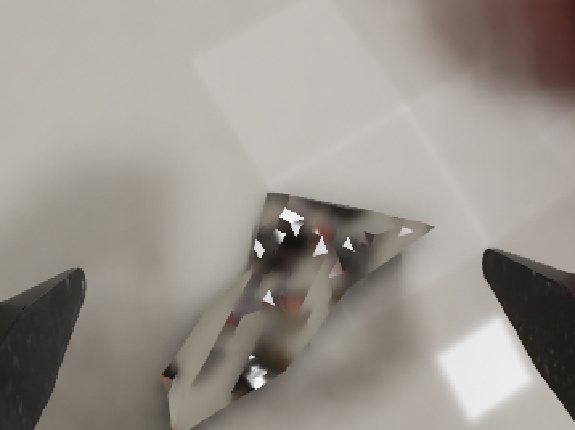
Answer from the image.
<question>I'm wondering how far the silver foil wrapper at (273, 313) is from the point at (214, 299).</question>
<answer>2.5 centimetres or so.</answer>
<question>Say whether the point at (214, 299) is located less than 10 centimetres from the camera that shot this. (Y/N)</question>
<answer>N</answer>
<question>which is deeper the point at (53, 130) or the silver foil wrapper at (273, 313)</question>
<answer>Farther: the point at (53, 130)</answer>
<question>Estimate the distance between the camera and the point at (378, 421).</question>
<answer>The camera is 15.8 centimetres from the point at (378, 421).</answer>
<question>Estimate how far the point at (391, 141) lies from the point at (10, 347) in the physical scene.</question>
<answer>Roughly 13.5 centimetres.</answer>
